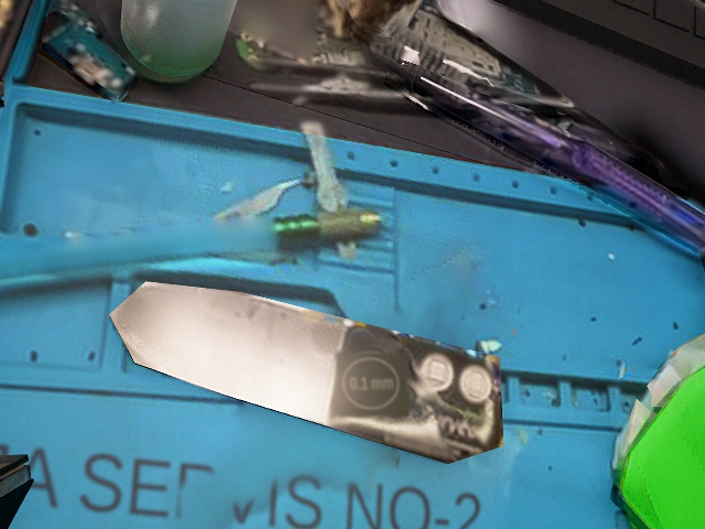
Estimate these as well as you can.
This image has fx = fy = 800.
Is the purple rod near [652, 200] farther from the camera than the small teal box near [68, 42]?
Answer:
Yes
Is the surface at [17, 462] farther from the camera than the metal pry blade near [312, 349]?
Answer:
No
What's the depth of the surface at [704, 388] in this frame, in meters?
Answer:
0.272 meters
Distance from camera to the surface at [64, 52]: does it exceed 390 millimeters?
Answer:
No
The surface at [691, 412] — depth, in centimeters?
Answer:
26.8 centimeters
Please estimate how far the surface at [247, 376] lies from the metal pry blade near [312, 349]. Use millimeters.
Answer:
21 millimeters
